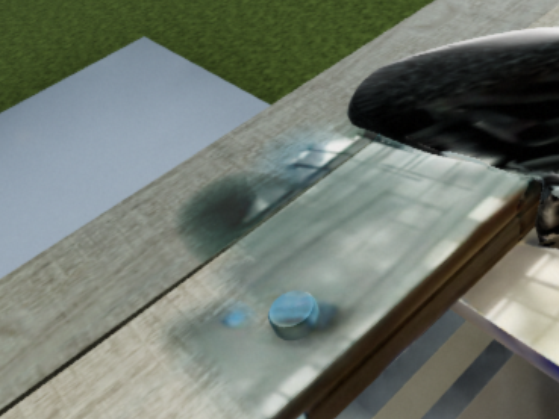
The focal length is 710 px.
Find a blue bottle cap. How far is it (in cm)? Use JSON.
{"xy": [296, 319], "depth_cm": 44.2}
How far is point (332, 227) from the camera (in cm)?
52.0
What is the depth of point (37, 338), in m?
0.496
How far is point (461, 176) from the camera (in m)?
0.535
